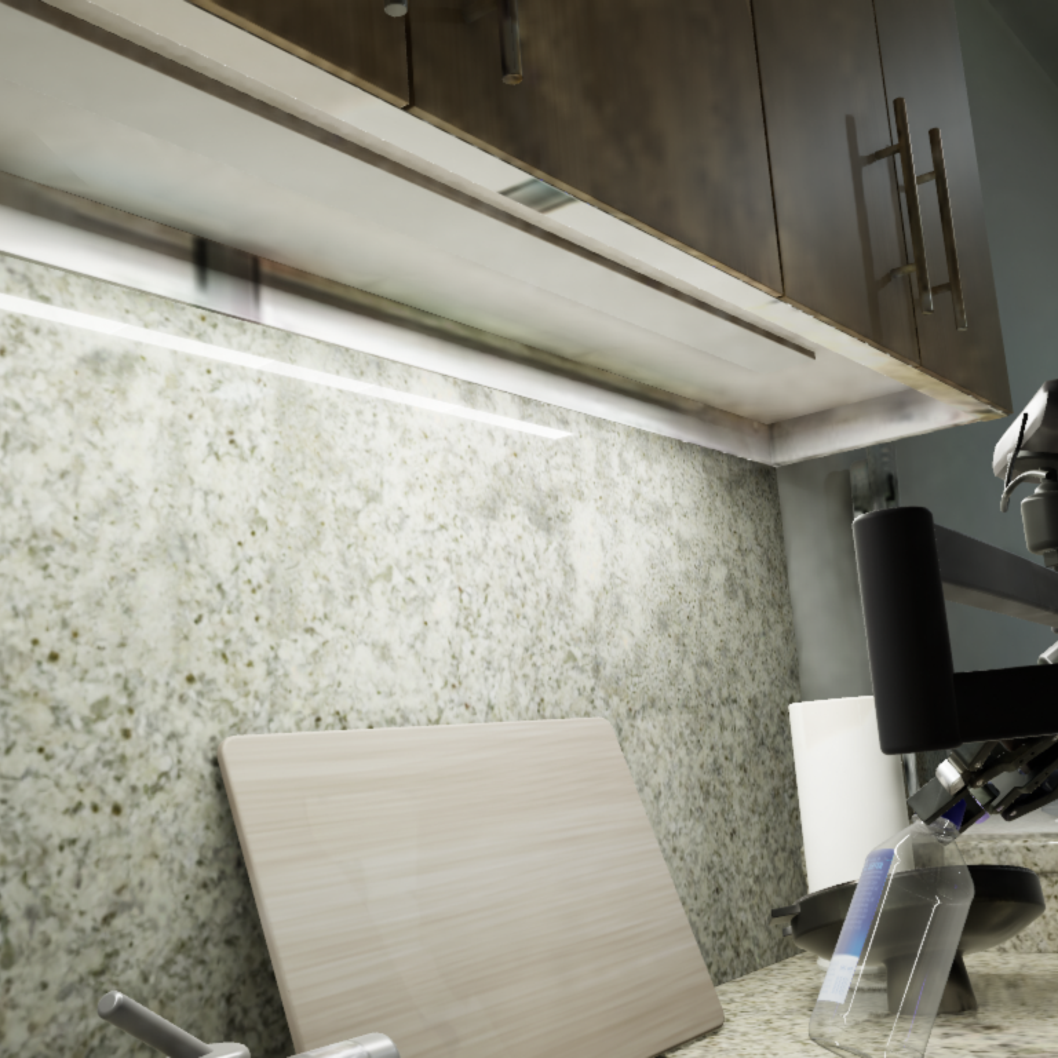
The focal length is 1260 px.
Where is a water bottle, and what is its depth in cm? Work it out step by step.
Pixel: (901, 969)
Edge pixels: (844, 922), (954, 956)
Size in the image = sqrt((954 - 844)^2 + (956 - 922)^2) = 115 px
Actual size: about 6.9 cm
Depth = focal length * actual size / size in the image = 1260 * 6.9 / 115 = 75.6 cm
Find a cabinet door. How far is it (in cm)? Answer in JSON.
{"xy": [841, 137], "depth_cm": 116.7}
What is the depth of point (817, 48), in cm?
115.7
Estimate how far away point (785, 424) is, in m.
1.61
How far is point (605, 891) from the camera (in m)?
1.09
